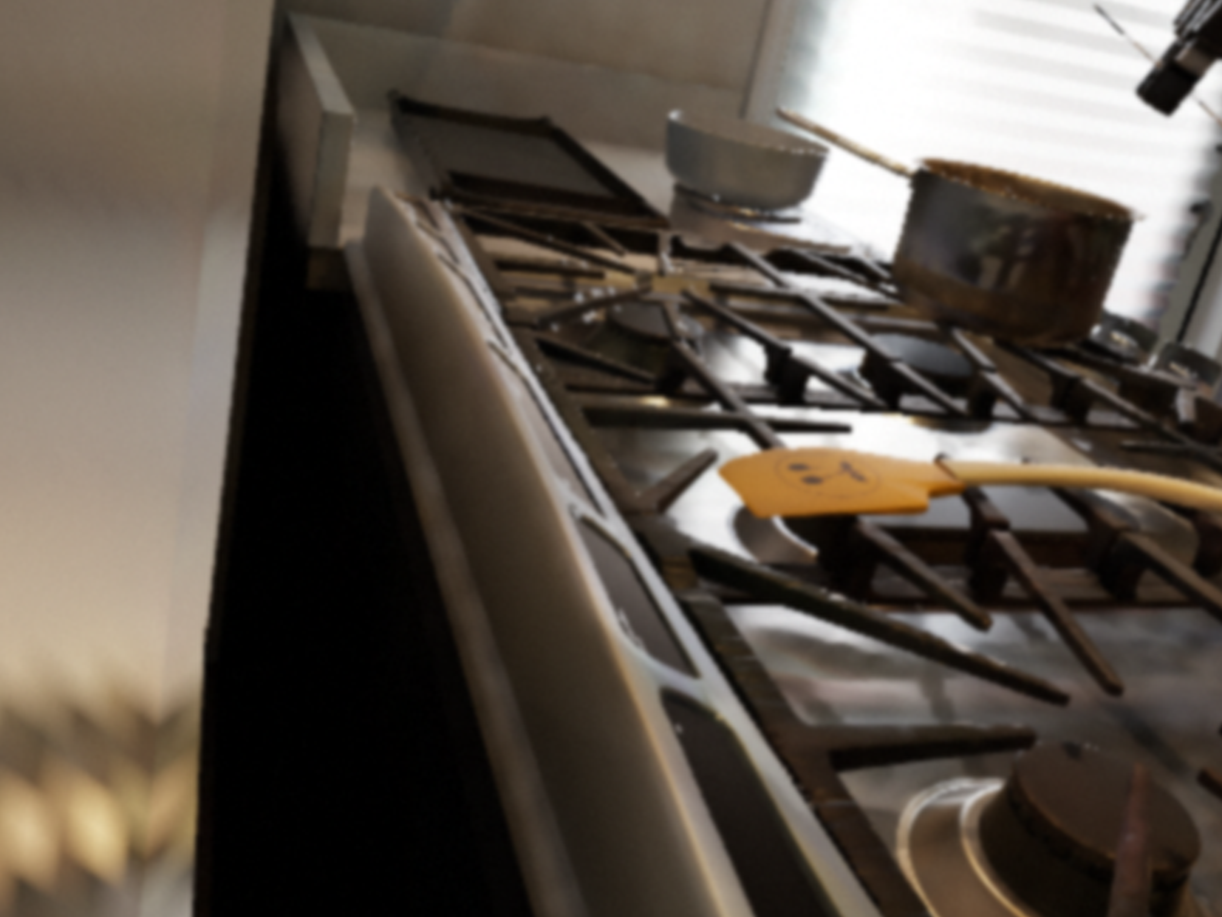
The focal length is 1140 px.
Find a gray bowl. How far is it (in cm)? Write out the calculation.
Pixel: (700, 165)
Edges: (665, 143), (819, 182)
Span in pixels = sqrt((819 - 665)^2 + (182 - 143)^2) = 159 px
Physical span ≈ 16.2 cm
Depth = focal length * physical span / span in pixels = 1140 * 16.2 / 159 = 116.2 cm
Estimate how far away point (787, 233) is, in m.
1.157
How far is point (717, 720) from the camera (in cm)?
31.4
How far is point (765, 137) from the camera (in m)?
1.274
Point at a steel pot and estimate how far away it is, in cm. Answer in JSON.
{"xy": [997, 270], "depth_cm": 80.4}
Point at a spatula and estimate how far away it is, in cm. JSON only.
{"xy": [818, 471], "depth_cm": 51.6}
